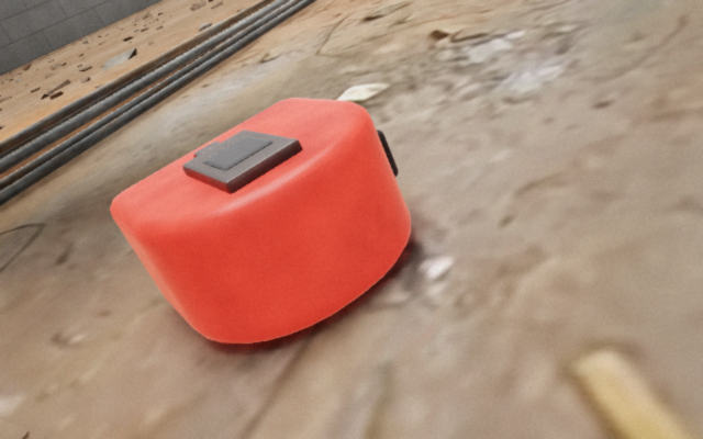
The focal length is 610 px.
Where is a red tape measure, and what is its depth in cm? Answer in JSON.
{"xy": [333, 233], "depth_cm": 13.6}
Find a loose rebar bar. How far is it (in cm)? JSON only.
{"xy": [111, 102], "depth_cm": 60.5}
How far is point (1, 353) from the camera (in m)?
0.196
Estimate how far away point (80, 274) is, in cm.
23.0
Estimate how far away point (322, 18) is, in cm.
60.6
